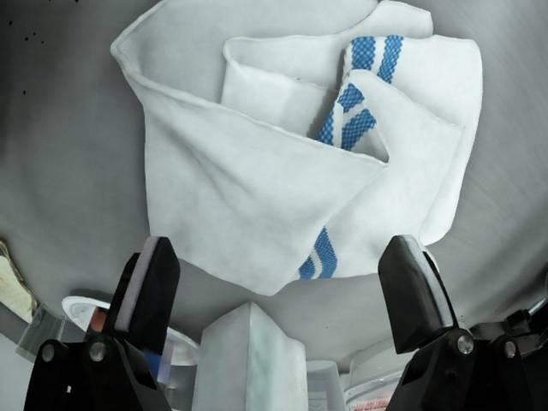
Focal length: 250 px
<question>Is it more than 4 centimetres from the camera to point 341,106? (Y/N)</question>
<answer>Y</answer>
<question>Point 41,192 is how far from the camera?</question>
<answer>~14.5 centimetres</answer>
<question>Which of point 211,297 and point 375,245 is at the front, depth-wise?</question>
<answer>point 375,245</answer>
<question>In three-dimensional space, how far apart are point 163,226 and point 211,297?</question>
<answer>~11.1 centimetres</answer>
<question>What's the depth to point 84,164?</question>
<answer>~13.2 centimetres</answer>
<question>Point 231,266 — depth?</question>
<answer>~14.6 centimetres</answer>
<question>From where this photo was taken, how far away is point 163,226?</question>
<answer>~14.3 centimetres</answer>
